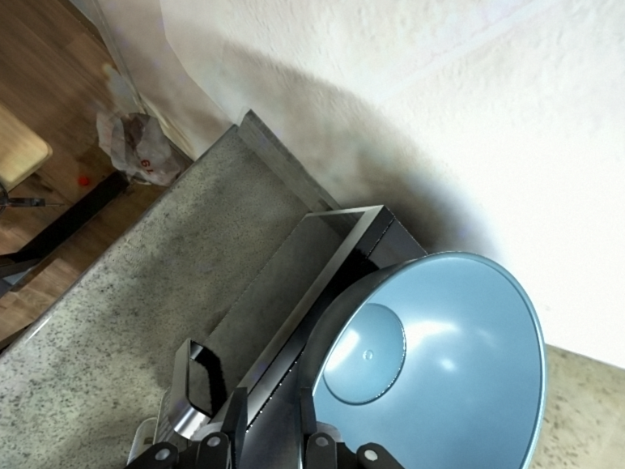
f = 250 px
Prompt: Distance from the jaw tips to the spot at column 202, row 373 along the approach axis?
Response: Roughly 25.7 cm ahead of the tips.

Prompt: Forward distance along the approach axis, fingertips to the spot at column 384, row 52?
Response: Looks like 7.0 cm.

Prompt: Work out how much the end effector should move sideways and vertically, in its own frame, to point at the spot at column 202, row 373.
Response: Move 12.9 cm to the left and 11.8 cm down.

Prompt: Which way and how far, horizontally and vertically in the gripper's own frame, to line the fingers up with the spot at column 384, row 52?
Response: The alignment correction needed for the spot at column 384, row 52 in gripper coordinates is 9.2 cm to the right and 25.9 cm up.

